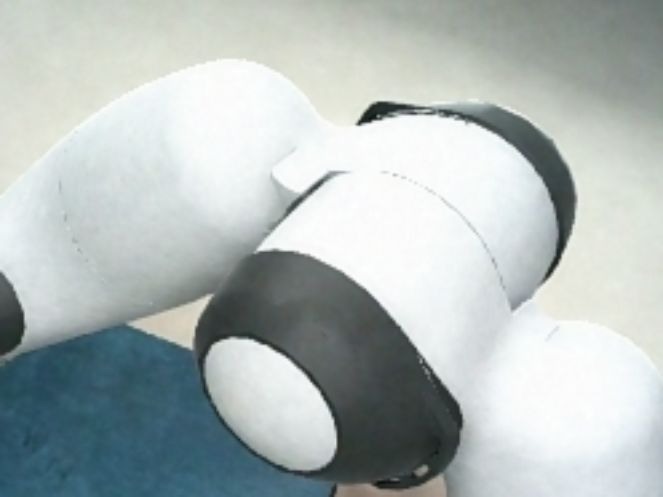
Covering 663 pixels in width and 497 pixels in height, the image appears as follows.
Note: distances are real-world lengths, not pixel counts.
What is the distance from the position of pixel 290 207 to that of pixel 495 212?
0.09 m

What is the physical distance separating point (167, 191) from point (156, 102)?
0.04 meters

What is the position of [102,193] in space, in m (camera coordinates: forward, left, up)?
(0.550, 0.107, 0.025)

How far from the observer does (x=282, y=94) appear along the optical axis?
1.774 feet

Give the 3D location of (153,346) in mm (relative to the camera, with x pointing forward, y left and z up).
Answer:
(1276, 195, -108)

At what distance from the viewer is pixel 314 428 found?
452 mm

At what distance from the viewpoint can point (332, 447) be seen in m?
0.46

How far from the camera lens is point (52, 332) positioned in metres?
0.61

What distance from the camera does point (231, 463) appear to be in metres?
1.19

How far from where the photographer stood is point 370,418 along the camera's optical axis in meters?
0.45

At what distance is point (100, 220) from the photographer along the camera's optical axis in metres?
0.56

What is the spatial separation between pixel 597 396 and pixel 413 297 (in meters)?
0.09

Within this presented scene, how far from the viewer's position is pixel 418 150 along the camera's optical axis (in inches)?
20.50

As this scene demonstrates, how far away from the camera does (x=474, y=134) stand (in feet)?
1.76

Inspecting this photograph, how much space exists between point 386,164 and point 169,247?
0.11 meters

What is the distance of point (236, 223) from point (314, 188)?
41 millimetres

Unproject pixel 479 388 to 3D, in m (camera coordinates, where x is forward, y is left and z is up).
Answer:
(0.483, -0.062, -0.059)

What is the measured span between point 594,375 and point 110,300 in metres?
0.25
